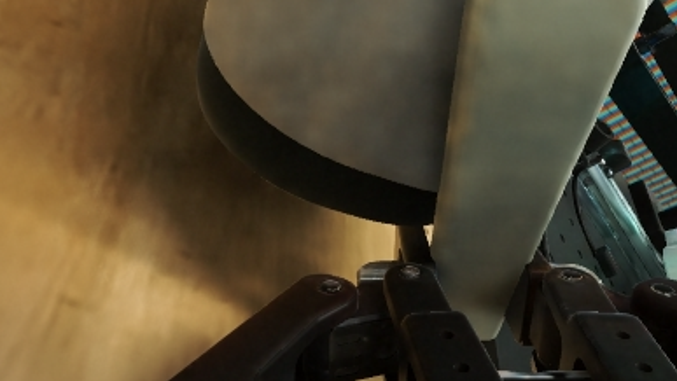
> How far off is pixel (x=497, y=9) from whoever took this picture?
84mm
> How far off is pixel (x=642, y=81) from whoever took this picture?
457mm
> How far off is pixel (x=642, y=343) from whoever took this picture?
89mm
> How far off is pixel (x=35, y=88) from whoever took this picture?
138mm
> How far off is pixel (x=77, y=369) from whoever took this picture?
119mm
